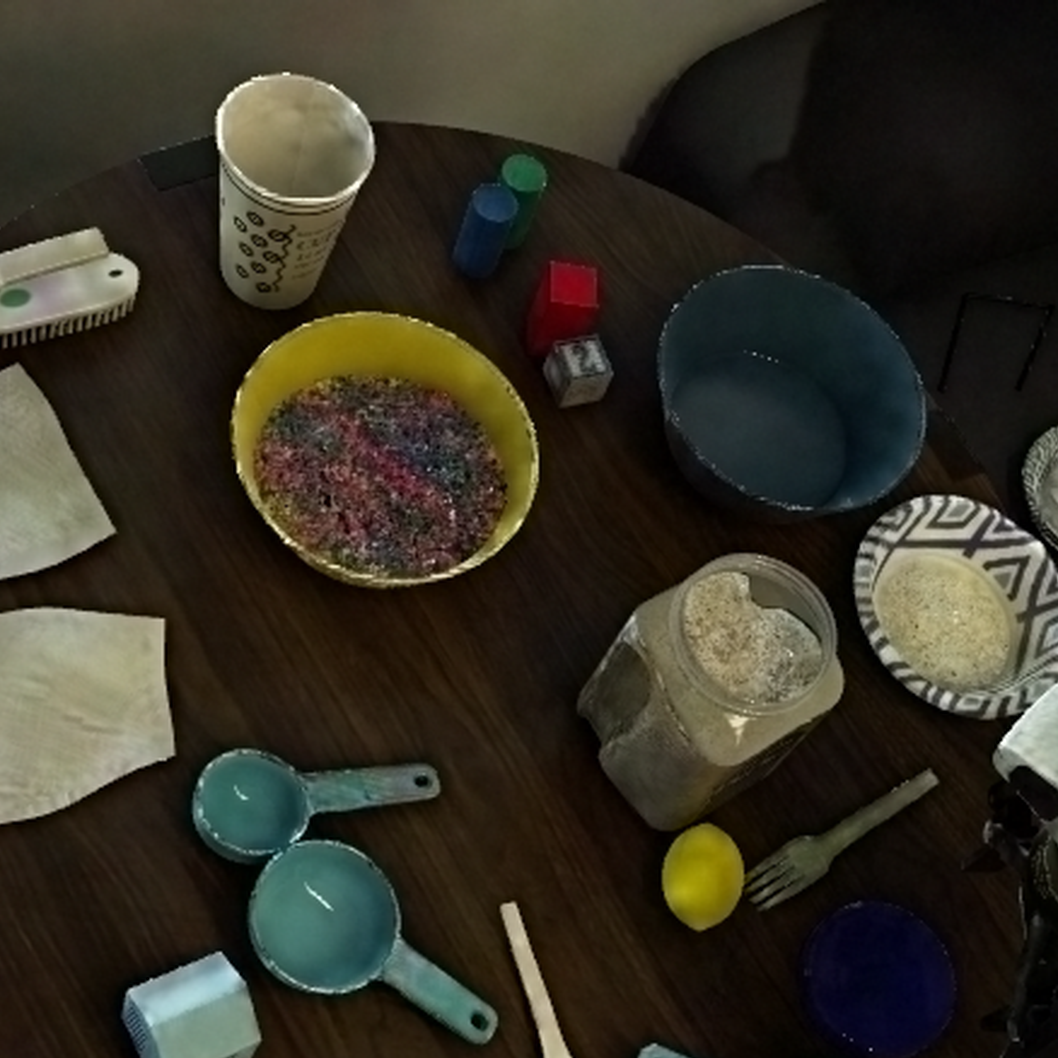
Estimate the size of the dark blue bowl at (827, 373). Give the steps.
True size ≈ 16.0 cm
Opposite edges: (761, 266), (817, 516)
Size in the image = √((817 − 761)² + (516 − 266)²) = 256 px
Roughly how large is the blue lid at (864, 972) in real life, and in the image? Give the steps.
True size ≈ 9.3 cm
Opposite edges: (816, 924), (933, 1040)
Size in the image = √((933 − 816)² + (1040 − 924)²) = 165 px
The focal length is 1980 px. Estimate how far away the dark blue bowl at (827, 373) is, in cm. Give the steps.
Distance = focal length × true size ÷ size in the image = 1980 × 16.0 ÷ 256 = 123.8 cm
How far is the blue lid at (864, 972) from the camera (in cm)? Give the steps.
Distance = focal length × true size ÷ size in the image = 1980 × 9.3 ÷ 165 = 111.6 cm
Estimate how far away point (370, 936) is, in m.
1.067
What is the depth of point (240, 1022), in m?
0.977
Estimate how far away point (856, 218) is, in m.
2.070
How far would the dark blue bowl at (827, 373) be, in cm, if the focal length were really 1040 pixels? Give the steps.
Distance = focal length × true size ÷ size in the image = 1040 × 16.0 ÷ 256 = 65.0 cm
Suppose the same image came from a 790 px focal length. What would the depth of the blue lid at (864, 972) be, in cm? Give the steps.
Distance = focal length × true size ÷ size in the image = 790 × 9.3 ÷ 165 = 44.5 cm
